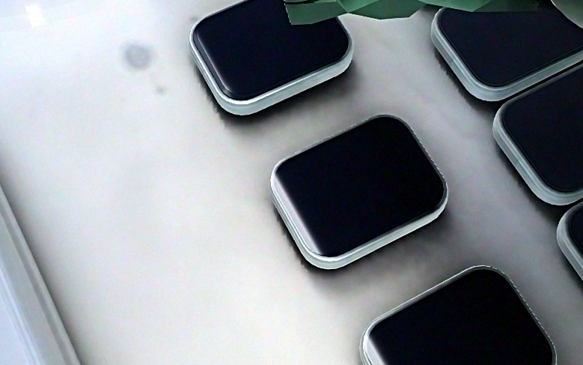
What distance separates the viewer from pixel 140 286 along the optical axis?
229mm

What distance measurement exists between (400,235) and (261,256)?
0.137ft

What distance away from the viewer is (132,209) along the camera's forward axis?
239 millimetres

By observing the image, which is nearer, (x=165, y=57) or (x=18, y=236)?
(x=18, y=236)

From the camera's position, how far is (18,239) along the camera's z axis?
0.628 feet

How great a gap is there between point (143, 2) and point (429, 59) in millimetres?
100

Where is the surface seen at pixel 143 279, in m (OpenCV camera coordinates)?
(-0.044, 0.028, 0.230)

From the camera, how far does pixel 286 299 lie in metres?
0.227

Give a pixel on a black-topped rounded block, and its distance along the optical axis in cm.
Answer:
(563,121), 23.7 cm

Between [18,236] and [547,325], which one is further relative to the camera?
[547,325]

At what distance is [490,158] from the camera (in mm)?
246

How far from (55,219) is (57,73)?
52 mm

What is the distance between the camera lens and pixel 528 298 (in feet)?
0.745

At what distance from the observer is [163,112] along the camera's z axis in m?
0.253

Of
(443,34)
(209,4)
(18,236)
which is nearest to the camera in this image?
(18,236)

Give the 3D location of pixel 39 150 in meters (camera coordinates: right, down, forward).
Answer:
(-0.080, -0.010, 0.248)

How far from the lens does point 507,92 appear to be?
244mm

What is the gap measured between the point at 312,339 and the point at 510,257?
0.065 metres
